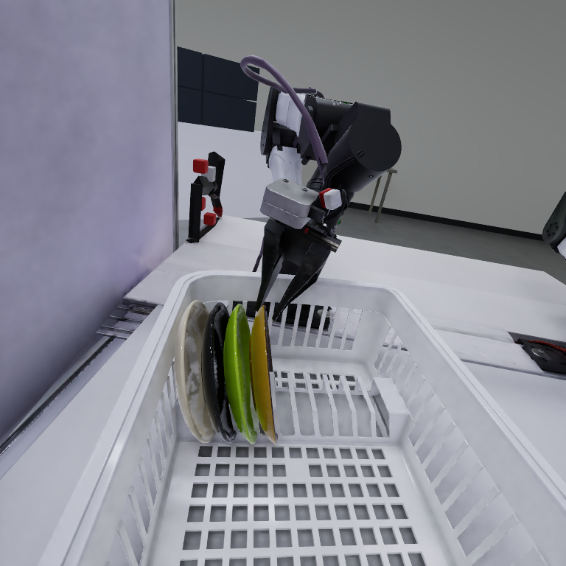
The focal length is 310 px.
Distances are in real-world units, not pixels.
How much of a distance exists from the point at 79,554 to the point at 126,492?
0.184 ft

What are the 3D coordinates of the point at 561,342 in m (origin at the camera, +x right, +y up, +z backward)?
(0.624, -0.133, -0.686)

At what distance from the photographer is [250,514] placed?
0.944 ft

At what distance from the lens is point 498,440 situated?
0.25 m

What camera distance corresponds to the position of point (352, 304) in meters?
0.46

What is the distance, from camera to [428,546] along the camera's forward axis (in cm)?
28.7

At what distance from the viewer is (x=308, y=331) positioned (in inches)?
18.62

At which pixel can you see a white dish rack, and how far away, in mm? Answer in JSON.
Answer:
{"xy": [165, 538], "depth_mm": 263}

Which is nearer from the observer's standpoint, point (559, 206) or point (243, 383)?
point (243, 383)

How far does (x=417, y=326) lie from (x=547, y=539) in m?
0.21

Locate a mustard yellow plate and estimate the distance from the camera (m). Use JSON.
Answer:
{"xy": [263, 388], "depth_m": 0.284}

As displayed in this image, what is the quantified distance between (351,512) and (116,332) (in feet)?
1.43

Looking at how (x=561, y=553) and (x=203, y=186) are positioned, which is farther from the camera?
(x=203, y=186)

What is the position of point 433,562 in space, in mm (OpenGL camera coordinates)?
(136, -252, -276)

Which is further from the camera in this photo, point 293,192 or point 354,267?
point 354,267

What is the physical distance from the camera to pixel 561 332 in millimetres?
719

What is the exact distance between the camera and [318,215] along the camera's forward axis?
0.26m

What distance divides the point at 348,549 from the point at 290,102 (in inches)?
22.99

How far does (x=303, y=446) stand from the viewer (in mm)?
357
